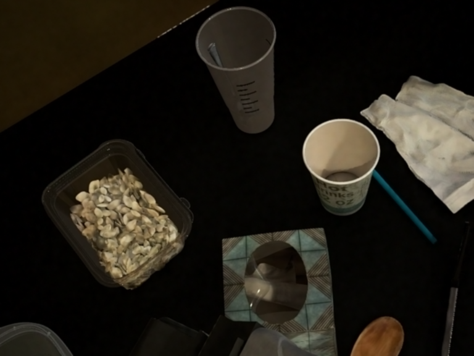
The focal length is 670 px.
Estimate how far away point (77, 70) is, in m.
1.028
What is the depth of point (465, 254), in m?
0.797
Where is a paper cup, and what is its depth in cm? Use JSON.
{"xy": [343, 164], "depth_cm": 87.8}
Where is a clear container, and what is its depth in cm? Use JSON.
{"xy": [115, 152], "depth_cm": 90.5}
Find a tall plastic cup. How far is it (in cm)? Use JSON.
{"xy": [247, 47], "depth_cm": 89.0}
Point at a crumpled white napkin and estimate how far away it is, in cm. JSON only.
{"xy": [448, 126], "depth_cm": 89.0}
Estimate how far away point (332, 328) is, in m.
0.671
